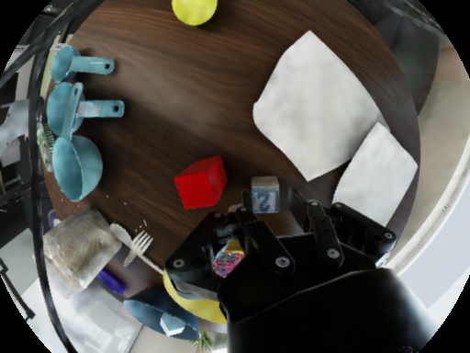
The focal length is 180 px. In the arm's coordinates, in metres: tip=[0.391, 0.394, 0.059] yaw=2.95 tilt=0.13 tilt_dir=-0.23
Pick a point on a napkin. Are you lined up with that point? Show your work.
Napkin: at (322, 119)
Going straight down, the gripper lands at: (267, 187)
Gap right in the image ≈ 0.058 m
Gap up in the image ≈ 0.075 m
Image right, in the arm's axes = (cos(yaw), sin(yaw)) = (cos(2.95), sin(2.95)) = (-0.982, 0.190)
Image up, in the arm's axes = (-sin(yaw), cos(yaw)) = (-0.190, -0.982)
Move = gap right * image right + gap up * image up = 0.058 * (-0.982, 0.190) + 0.075 * (-0.190, -0.982) = (-0.071, -0.063) m
Goal = tip + move = (0.391, 0.394) + (-0.071, -0.063) = (0.320, 0.331) m
Length of the move = sqrt((-0.071)^2 + (-0.063)^2) = 0.095 m
Lined up (within 0.02 m)? 0.095 >= 0.02, so no
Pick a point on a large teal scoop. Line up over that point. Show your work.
Large teal scoop: at (72, 153)
Going straight down, the gripper lands at: (267, 187)
Gap right in the image ≈ -0.290 m
Gap up in the image ≈ 0.058 m
Image right, in the arm's axes = (cos(yaw), sin(yaw)) = (cos(2.95), sin(2.95)) = (-0.982, 0.190)
Image up, in the arm's axes = (-sin(yaw), cos(yaw)) = (-0.190, -0.982)
Move = gap right * image right + gap up * image up = -0.290 * (-0.982, 0.190) + 0.058 * (-0.190, -0.982) = (0.274, -0.112) m
Goal = tip + move = (0.391, 0.394) + (0.274, -0.112) = (0.665, 0.282) m
Length of the move = sqrt(0.274^2 + (-0.112)^2) = 0.296 m
Lined up before the move (within 0.02 m)? 0.296 >= 0.02, so no
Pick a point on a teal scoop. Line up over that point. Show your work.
Teal scoop: at (78, 62)
Going straight down, the gripper lands at: (267, 187)
Gap right in the image ≈ -0.246 m
Gap up in the image ≈ 0.191 m
Image right, in the arm's axes = (cos(yaw), sin(yaw)) = (cos(2.95), sin(2.95)) = (-0.982, 0.190)
Image up, in the arm's axes = (-sin(yaw), cos(yaw)) = (-0.190, -0.982)
Move = gap right * image right + gap up * image up = -0.246 * (-0.982, 0.190) + 0.191 * (-0.190, -0.982) = (0.205, -0.234) m
Goal = tip + move = (0.391, 0.394) + (0.205, -0.234) = (0.596, 0.160) m
Length of the move = sqrt(0.205^2 + (-0.234)^2) = 0.311 m
Lined up before the move (within 0.02 m)? 0.311 >= 0.02, so no
